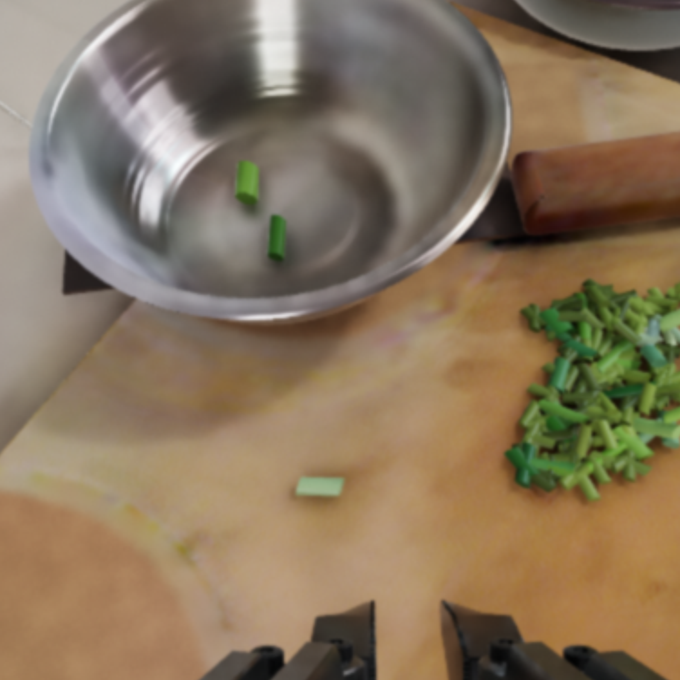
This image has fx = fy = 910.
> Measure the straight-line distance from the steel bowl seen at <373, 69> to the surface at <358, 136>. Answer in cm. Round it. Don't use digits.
three centimetres
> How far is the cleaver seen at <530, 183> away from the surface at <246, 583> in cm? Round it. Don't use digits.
eighteen centimetres
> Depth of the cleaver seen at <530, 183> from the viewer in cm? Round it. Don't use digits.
thirty-four centimetres
